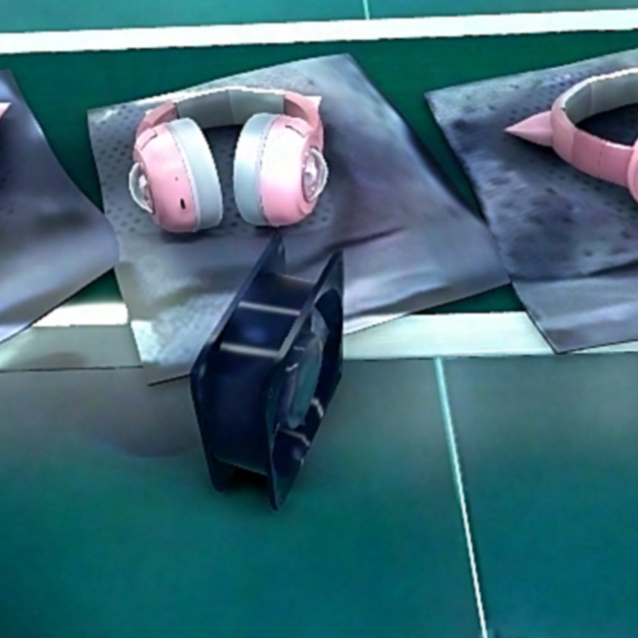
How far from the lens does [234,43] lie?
878 mm

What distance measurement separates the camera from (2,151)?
74.0cm

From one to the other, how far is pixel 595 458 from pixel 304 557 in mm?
203

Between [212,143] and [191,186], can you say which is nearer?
[191,186]

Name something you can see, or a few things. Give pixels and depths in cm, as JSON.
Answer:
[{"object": "black fan", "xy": [287, 385], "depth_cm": 44.0}]

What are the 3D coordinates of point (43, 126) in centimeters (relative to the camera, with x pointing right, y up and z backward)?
(-27.7, 19.2, -77.9)

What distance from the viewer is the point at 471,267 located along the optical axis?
61.5 centimetres

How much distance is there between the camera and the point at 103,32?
90.4 cm

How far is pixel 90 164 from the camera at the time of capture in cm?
73.3

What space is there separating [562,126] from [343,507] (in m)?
0.399

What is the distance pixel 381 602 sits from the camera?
17.08 inches

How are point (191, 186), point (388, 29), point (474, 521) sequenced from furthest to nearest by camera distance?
point (388, 29) > point (191, 186) > point (474, 521)

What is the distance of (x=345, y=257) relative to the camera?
2.050 ft

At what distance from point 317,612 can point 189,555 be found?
0.283ft

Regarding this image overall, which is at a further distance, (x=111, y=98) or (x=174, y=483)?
(x=111, y=98)

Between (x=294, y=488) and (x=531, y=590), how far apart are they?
0.516 ft

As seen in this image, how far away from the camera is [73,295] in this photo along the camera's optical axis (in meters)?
0.608

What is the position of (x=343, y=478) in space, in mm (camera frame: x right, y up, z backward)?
(16, -105, -492)
